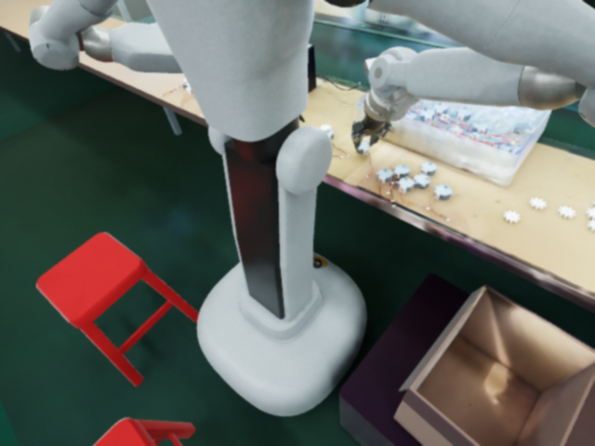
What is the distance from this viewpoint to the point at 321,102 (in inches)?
45.24

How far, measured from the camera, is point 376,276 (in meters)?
1.549

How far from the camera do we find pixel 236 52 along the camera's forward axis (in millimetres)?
485

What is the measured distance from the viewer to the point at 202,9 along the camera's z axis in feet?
1.453

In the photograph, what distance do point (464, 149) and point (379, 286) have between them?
0.825 metres

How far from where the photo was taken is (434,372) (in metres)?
0.894

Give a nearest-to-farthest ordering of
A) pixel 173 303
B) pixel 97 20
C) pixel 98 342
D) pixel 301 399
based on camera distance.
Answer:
1. pixel 97 20
2. pixel 301 399
3. pixel 98 342
4. pixel 173 303

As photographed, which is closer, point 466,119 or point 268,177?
point 268,177

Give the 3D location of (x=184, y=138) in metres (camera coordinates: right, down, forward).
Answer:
(-0.803, -0.598, 2.422)

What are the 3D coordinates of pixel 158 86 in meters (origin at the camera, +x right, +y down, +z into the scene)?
(-0.549, -0.538, 1.345)

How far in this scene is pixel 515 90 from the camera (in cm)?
43.4

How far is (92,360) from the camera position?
1428 mm

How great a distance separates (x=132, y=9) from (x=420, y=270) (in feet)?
7.228

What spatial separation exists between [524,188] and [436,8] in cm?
61.9

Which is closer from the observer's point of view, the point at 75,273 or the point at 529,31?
the point at 529,31

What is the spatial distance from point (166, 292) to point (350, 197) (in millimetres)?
1068

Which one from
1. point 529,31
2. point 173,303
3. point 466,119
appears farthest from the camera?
point 173,303

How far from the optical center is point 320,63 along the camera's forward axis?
52.71 inches

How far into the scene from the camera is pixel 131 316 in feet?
5.061

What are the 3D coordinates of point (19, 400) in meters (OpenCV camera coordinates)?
(-1.104, 0.702, 1.351)

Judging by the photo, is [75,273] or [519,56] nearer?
[519,56]

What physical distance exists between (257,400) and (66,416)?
0.816 meters

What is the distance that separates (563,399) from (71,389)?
5.300ft
